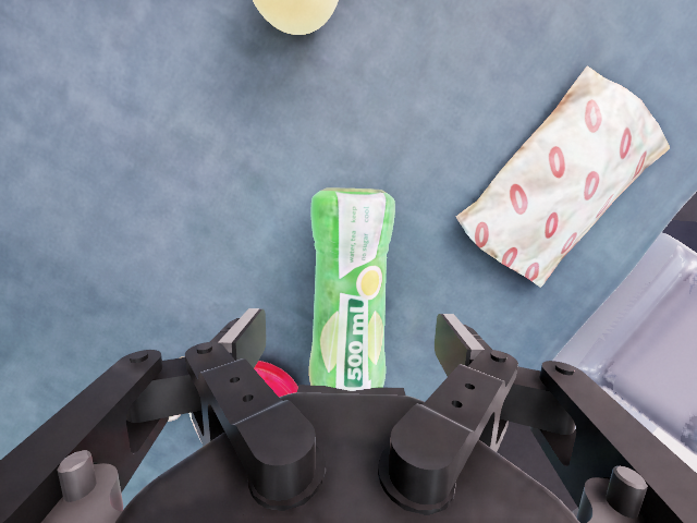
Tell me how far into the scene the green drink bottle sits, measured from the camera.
210 mm
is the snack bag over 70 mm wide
yes
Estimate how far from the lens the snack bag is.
229 mm
